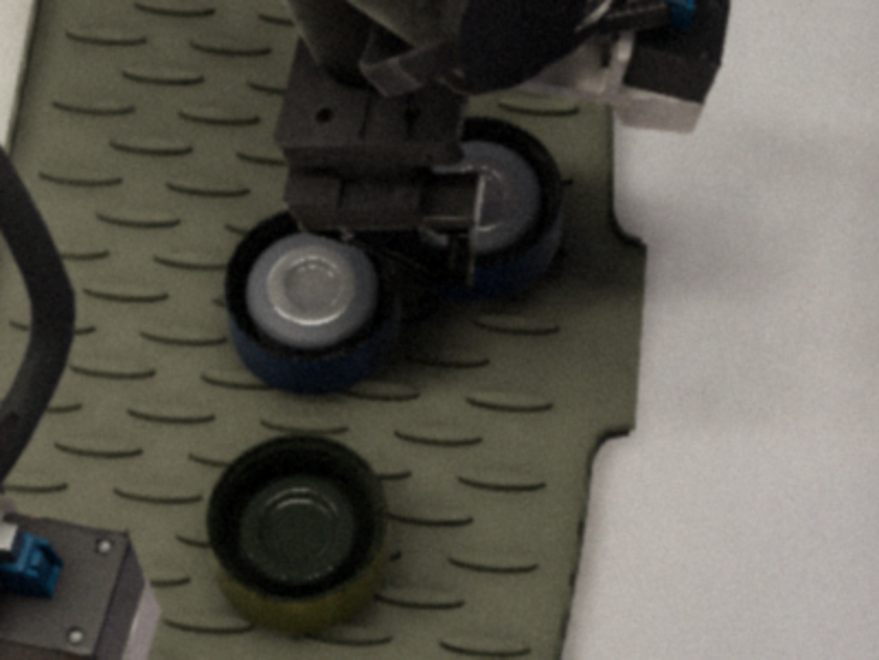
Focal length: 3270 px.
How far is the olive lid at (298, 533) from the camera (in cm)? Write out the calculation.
Actual size ≈ 7.0 cm
Edges: (298, 434), (298, 633)
Size in the image = 633 - 434 = 199 px
Depth = focal length * actual size / size in the image = 3270 * 7.0 / 199 = 115.0 cm
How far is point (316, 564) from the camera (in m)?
1.158
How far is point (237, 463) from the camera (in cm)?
116.9
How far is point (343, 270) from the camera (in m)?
1.213
